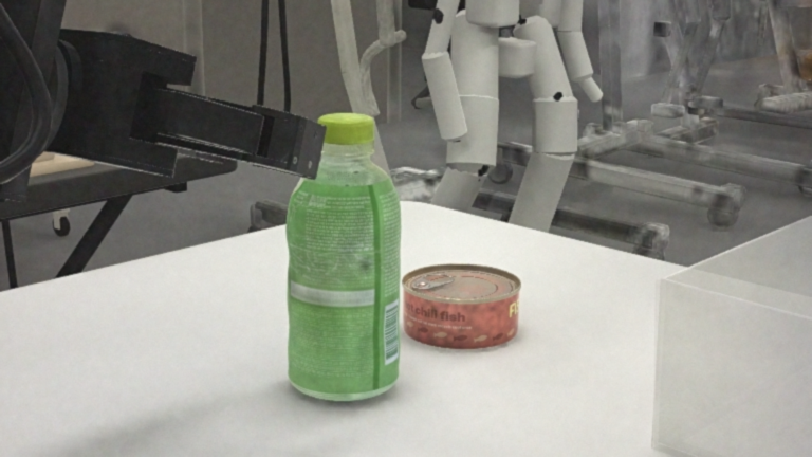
1. Is the green bottle at pixel (327, 340) more than 3 cm wide, edge to edge?
yes
2. How long do you think the green bottle at pixel (327, 340) is in cm? A rough figure will do. Just the number.
14
